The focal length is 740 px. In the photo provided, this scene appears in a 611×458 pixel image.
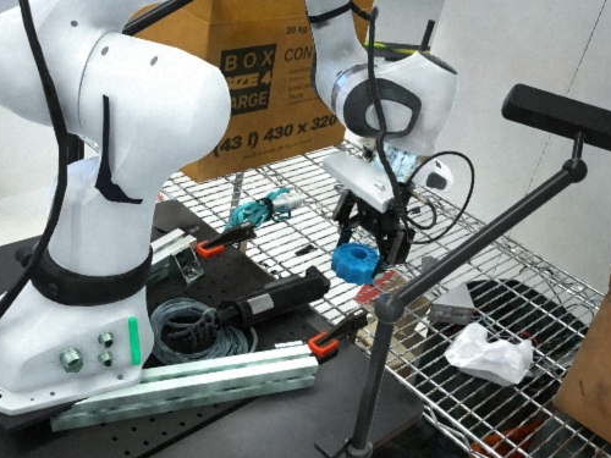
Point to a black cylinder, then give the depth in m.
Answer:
(295,285), 1.090 m

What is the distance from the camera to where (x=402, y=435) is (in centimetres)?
143.0

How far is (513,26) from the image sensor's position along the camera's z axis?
2.072 meters

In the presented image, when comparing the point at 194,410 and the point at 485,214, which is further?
the point at 485,214

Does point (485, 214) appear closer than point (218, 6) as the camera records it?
No

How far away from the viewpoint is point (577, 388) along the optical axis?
42.25 inches

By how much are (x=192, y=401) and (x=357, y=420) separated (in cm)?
20.6

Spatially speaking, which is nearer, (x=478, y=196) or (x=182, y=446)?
(x=182, y=446)

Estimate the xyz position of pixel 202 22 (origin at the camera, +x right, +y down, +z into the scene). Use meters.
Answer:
(-0.181, -0.361, 1.312)

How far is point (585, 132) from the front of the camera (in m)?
0.810

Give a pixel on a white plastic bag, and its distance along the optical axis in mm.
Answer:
(507, 358), 1107 mm

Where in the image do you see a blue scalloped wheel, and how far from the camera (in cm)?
[346, 263], 117.2 cm

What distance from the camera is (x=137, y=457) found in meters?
0.833

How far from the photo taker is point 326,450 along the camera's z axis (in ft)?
2.945

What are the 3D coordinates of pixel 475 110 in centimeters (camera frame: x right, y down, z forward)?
(51.1, -35.5, 222.6)

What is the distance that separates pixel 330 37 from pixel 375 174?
0.206 m

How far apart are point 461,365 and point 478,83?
50.49 inches

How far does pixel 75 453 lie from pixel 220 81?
442 mm

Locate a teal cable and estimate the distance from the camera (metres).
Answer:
[256, 208], 1.354 metres

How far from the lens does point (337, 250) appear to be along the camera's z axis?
1197 millimetres

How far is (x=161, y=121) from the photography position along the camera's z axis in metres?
0.693
